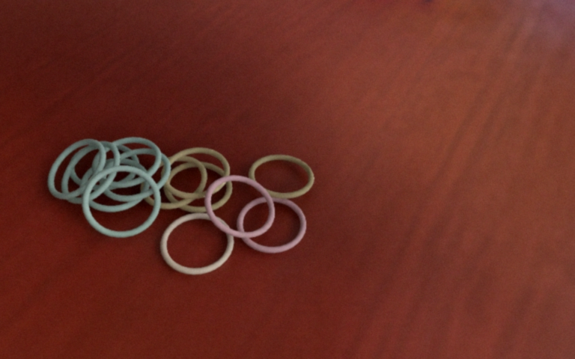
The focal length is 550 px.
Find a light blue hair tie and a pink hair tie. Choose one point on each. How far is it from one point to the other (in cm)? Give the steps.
Light blue hair tie: at (144, 225), depth ≈ 15.3 cm
Pink hair tie: at (225, 229), depth ≈ 15.1 cm
Difference in the image plane ≈ 2.3 cm
Depth difference = 15.3 - 15.1 = 0.2 cm
Straight-line distance = √(difference in the image plane² + depth difference²) = √(2.3² + 0.2²) = 2.3 cm
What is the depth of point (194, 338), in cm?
13.5
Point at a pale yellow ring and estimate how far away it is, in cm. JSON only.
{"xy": [311, 181], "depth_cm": 17.0}
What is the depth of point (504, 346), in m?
0.143
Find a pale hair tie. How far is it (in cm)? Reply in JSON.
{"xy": [164, 240], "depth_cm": 15.2}
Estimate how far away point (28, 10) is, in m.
0.225
